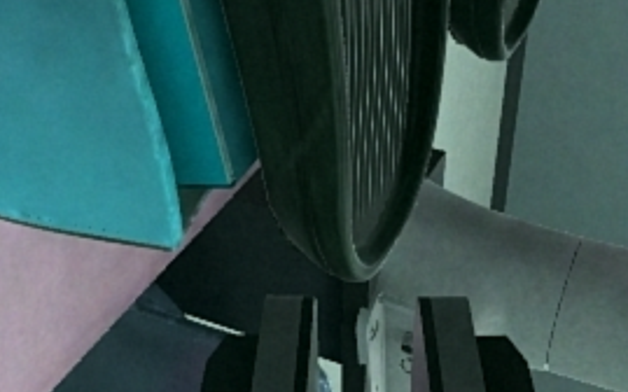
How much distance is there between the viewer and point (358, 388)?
2.434 feet

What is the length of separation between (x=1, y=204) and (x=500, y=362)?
162 millimetres

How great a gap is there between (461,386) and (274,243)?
61.5 centimetres

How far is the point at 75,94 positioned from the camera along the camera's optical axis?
8.28 inches

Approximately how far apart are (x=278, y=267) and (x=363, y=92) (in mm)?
501

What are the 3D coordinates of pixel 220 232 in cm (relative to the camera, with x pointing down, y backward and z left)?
(3.0, -74.1, 7.5)

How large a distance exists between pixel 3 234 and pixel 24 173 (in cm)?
10.7

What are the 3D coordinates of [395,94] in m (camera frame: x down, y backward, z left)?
(-0.029, -0.264, -0.024)

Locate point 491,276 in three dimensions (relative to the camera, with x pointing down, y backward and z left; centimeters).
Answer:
(6.1, -68.1, -13.4)

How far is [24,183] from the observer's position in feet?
0.759

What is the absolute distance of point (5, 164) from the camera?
230mm

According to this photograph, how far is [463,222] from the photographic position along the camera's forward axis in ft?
2.314

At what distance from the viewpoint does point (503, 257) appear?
26.93 inches

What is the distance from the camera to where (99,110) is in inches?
8.28

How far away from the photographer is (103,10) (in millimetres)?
191

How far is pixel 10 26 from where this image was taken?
20.6 centimetres

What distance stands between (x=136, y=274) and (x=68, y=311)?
4.7 cm
